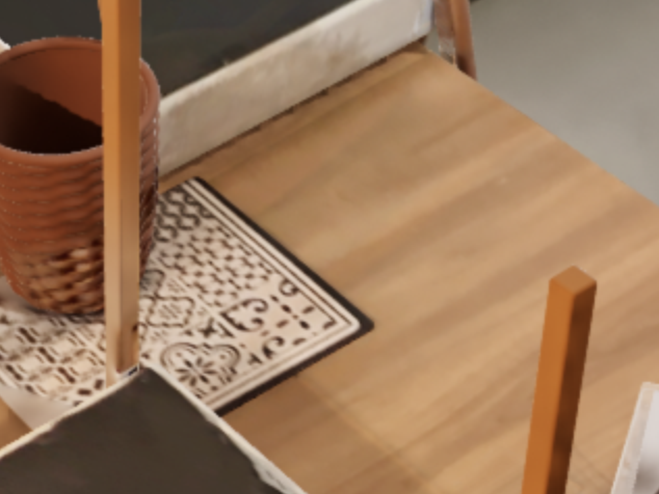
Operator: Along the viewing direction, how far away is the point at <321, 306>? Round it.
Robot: 215 cm
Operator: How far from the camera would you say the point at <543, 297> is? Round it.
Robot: 216 cm
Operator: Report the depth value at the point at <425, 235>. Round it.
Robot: 222 cm
